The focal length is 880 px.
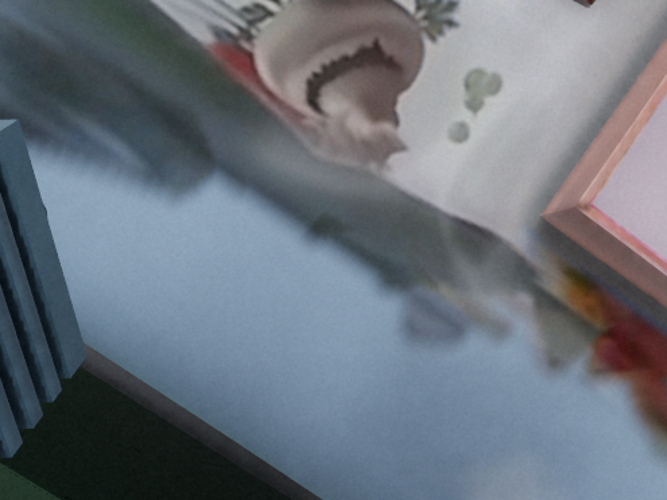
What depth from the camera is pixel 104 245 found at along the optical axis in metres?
0.30

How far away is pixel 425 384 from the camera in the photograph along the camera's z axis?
28.7 cm

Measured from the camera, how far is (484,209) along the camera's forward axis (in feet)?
0.93

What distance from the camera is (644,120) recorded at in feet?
0.55

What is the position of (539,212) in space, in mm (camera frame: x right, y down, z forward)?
(68, -12, 283)

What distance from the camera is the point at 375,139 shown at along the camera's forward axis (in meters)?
0.28

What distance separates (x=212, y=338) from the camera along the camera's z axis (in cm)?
29.8

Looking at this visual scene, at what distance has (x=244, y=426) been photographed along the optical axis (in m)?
0.31

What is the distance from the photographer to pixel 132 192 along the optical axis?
0.962 feet

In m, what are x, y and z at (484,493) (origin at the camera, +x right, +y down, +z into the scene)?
(0.050, 0.081, 0.286)

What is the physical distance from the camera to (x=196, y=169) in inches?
11.39
